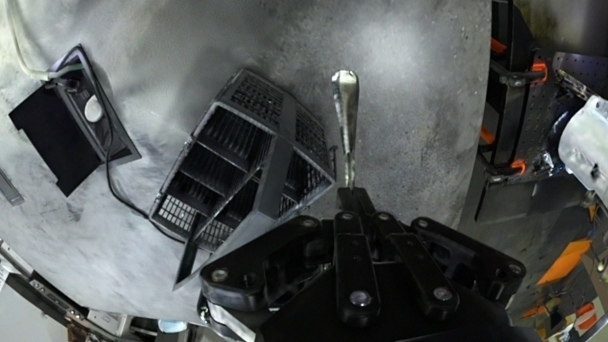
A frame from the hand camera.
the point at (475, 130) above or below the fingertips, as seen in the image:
above
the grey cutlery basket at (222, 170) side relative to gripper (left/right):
left
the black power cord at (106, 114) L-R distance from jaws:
33.8 cm left
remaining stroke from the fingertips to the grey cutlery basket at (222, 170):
16.5 cm
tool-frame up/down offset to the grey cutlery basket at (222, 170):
3.3 cm down
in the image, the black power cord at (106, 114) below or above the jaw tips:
above
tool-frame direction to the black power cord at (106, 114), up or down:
up
